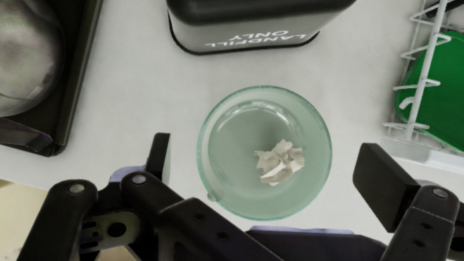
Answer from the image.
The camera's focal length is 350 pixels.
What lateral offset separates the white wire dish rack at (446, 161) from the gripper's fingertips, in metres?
right 0.193 metres

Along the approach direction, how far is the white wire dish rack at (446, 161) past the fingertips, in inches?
4.7 inches

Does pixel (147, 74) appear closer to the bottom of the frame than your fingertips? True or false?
false

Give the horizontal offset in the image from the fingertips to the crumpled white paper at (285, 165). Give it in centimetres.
right 6.6 centimetres

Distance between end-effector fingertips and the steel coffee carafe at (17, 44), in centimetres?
27.1 centimetres

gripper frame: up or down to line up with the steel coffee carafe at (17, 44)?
up

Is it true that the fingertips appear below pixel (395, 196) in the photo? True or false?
false

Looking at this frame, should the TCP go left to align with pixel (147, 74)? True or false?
true

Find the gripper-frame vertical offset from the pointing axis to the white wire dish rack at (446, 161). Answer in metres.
down 0.079 metres

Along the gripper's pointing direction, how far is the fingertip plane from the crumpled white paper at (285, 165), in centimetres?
18.6 centimetres

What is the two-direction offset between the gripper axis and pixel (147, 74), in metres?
left 0.098 metres, then down 0.042 metres

